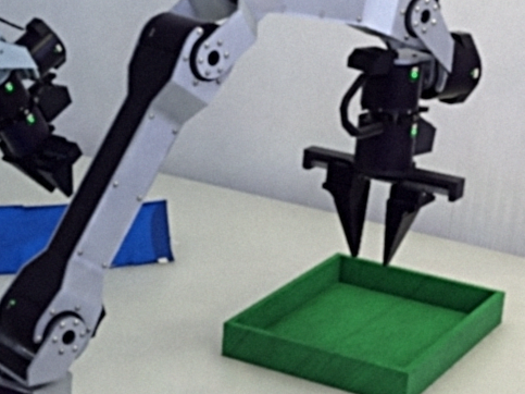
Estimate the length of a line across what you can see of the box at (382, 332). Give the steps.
Real span ≈ 23.5 cm
Edges: (255, 303), (467, 352)
Span in pixels = sqrt((467 - 255)^2 + (352 - 303)^2) = 218 px
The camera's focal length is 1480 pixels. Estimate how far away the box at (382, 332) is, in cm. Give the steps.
Depth = focal length * real span / span in pixels = 1480 * 23.5 / 218 = 159.5 cm
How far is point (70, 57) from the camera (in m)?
2.281
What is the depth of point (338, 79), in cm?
202.2
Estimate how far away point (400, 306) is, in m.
1.738
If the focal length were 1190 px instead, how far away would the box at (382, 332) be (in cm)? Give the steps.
Depth = focal length * real span / span in pixels = 1190 * 23.5 / 218 = 128.3 cm
